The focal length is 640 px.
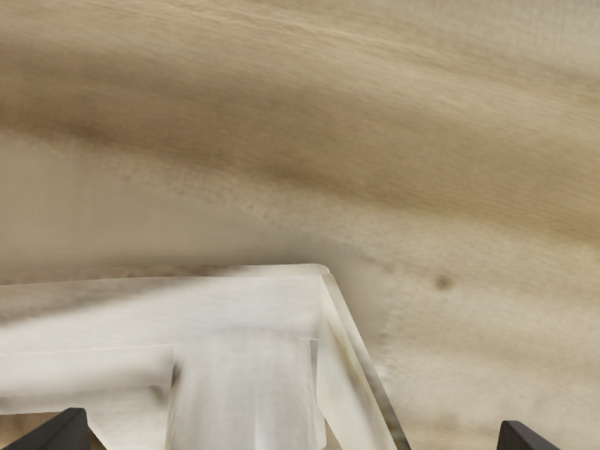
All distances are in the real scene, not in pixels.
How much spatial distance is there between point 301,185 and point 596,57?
0.054 meters

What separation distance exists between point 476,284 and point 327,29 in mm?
60

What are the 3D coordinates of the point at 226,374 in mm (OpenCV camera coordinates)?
(-12, 24, 103)

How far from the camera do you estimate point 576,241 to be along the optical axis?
0.125m

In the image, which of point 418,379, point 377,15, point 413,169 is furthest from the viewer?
point 418,379

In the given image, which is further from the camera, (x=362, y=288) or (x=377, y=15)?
(x=362, y=288)

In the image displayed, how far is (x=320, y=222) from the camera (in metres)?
0.125

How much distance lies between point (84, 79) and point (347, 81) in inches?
1.87

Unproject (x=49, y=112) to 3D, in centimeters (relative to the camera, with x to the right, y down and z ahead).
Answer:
(-4.7, -2.1, 11.8)

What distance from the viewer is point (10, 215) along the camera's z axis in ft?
0.416

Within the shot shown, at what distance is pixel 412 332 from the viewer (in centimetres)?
13.4

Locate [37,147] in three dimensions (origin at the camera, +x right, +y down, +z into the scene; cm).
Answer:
(-5.0, -1.5, 12.1)

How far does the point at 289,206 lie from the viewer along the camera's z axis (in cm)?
12.4

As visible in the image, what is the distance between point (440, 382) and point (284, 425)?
55 mm

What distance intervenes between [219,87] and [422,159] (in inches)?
1.55

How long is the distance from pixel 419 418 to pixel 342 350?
0.055 metres

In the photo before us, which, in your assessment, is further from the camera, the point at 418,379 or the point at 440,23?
the point at 418,379

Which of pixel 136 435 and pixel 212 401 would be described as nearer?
pixel 212 401

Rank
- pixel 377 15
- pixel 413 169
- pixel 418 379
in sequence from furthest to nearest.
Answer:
pixel 418 379 → pixel 413 169 → pixel 377 15

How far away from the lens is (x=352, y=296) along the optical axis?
0.131 meters

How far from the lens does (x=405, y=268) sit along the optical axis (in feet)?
0.421

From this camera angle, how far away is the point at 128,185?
12.3 centimetres

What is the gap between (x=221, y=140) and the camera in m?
0.119
